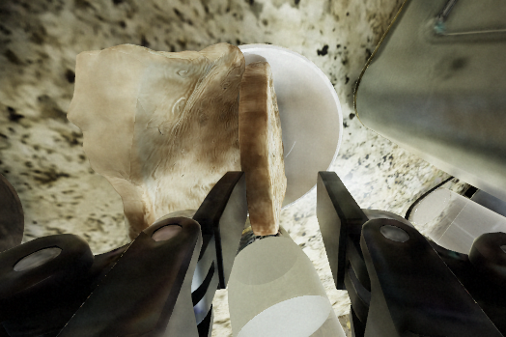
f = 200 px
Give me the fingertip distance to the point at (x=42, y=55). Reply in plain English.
The distance separating the point at (x=42, y=55) from the fingertips is 158 millimeters.
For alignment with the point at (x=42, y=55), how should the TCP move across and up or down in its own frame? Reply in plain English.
To line the gripper up with the point at (x=42, y=55) in its own frame, it should move 137 millimeters left and 62 millimeters up.
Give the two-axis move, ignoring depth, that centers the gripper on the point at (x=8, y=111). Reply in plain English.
To line the gripper up with the point at (x=8, y=111), it should move 165 millimeters left and 31 millimeters up.
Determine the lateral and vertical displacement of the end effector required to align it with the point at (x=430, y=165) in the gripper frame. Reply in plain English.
To line the gripper up with the point at (x=430, y=165) in its own frame, it should move 211 millimeters right and 52 millimeters down.
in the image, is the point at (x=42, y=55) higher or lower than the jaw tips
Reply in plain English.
The point at (x=42, y=55) is higher in the image.
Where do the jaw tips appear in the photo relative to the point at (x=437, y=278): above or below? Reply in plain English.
In the photo, the jaw tips are above the point at (x=437, y=278).
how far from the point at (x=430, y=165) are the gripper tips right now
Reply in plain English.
The point at (x=430, y=165) sits 287 millimeters from the gripper's fingertips.
